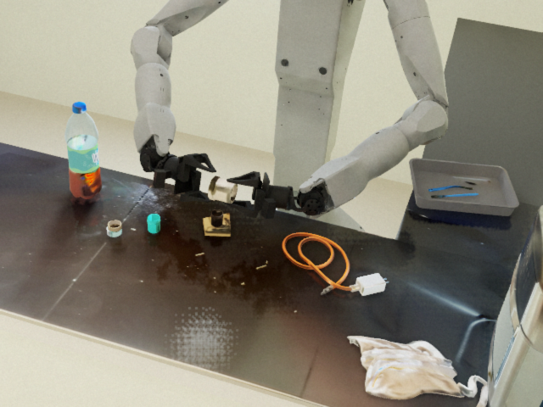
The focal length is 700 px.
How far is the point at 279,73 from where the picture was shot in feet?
7.05

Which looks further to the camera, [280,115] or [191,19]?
[280,115]

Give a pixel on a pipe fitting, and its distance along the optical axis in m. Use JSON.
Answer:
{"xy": [227, 192], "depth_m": 1.712}

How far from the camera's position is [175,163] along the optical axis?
1.81 metres

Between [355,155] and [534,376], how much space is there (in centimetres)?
73.7

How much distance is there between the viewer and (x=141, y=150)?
6.319ft

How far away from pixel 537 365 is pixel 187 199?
919 mm

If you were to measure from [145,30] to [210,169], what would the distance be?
1.923 ft

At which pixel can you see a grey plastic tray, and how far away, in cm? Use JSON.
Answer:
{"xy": [473, 175], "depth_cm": 216.7}

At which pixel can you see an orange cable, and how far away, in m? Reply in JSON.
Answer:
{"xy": [357, 287], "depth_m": 1.699}

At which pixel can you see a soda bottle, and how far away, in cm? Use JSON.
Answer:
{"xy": [87, 170], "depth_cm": 186.9}

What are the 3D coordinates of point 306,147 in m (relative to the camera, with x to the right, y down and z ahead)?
(0.117, -0.188, 2.331)

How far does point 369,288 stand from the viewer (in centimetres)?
169.4

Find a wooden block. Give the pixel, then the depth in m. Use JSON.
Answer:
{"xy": [216, 231], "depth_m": 1.837}

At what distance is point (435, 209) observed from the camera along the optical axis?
201.4 cm

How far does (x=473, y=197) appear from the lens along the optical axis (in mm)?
2076

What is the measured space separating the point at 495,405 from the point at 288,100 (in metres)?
1.19

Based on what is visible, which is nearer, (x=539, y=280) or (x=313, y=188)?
(x=539, y=280)

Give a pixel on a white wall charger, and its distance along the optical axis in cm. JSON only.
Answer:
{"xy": [379, 284], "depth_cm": 170.2}

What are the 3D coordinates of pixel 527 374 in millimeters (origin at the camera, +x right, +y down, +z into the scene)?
(478, 319, 1306)

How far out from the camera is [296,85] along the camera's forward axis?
2193mm

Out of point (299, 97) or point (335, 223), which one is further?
point (335, 223)

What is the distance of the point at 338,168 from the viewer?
69.96 inches
